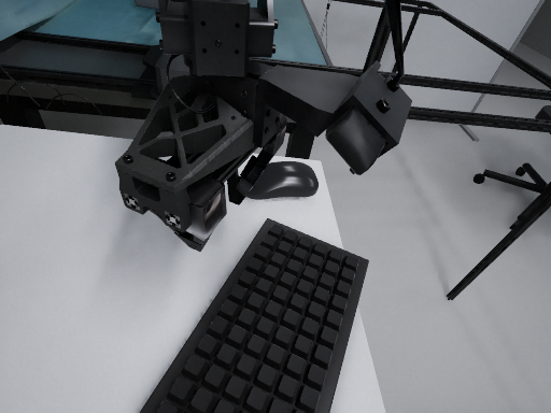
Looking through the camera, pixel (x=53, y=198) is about 390 millimetres away.
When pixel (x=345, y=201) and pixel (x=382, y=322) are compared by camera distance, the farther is pixel (x=345, y=201).
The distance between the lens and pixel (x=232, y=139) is 186 millimetres.
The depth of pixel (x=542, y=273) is 1404 millimetres.
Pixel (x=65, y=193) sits 398 millimetres from the camera.
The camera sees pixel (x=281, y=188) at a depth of 429 millimetres.
